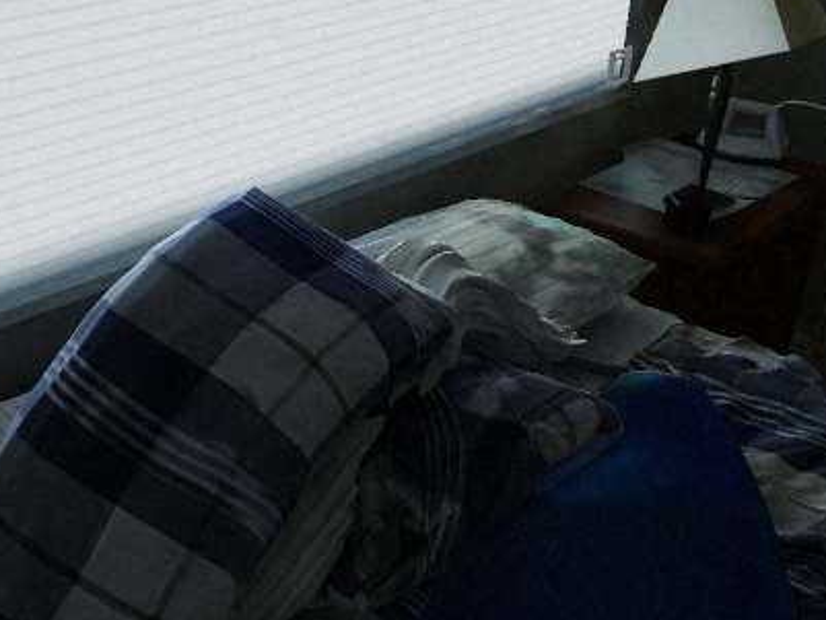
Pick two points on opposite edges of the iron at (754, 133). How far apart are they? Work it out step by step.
Physical span ≈ 13.9 cm
Edges: (747, 164), (762, 103)
Apparent span = √((762 − 747)² + (164 − 103)²) = 63 px
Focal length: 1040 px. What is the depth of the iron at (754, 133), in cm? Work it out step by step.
Depth = focal length × physical span / apparent span = 1040 × 13.9 / 63 = 229.5 cm
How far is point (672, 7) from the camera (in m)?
1.956
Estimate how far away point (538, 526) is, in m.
1.220
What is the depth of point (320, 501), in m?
1.165
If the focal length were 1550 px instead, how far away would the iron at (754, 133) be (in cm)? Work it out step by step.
Depth = focal length × physical span / apparent span = 1550 × 13.9 / 63 = 342.0 cm
